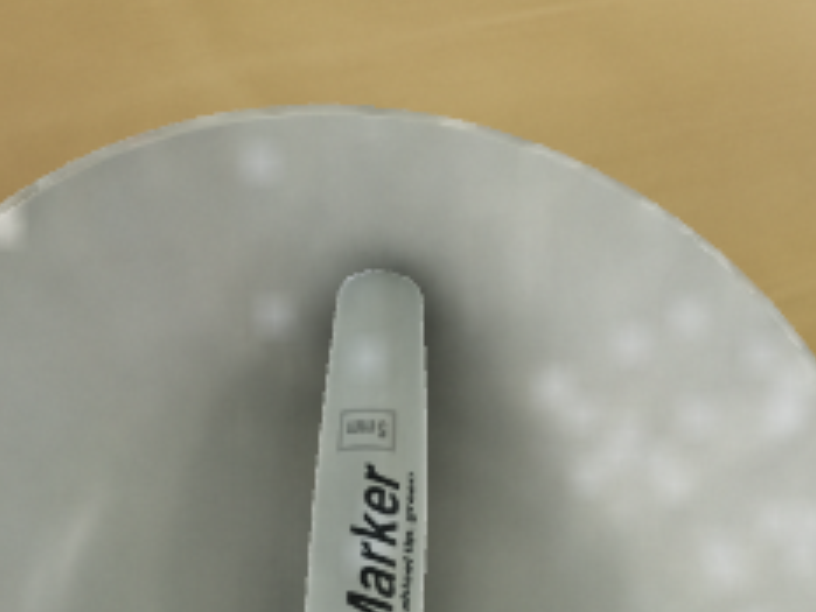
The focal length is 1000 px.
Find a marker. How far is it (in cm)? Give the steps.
Location: (383, 421)
Edge pixels: (315, 489), (426, 496)
Span in the image = sqrt((426 - 315)^2 + (496 - 489)^2) = 111 px
Physical span: about 2.0 cm
Distance from the camera = focal length * physical span / span in the image = 1000 * 2.0 / 111 = 18.0 cm
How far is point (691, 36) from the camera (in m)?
0.29
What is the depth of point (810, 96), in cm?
27.8
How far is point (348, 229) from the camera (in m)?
0.19
